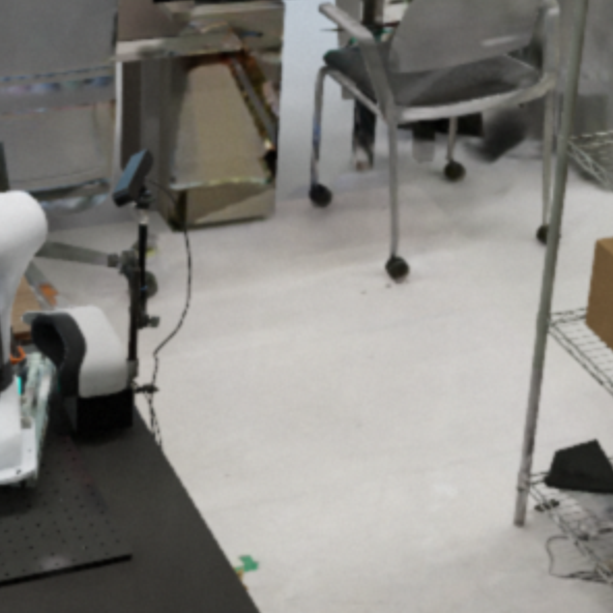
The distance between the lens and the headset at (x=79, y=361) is 3.16 meters.
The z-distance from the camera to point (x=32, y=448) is 3.08 meters.
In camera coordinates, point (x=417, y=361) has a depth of 4.89 meters.
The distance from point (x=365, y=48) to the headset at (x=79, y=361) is 2.05 meters.
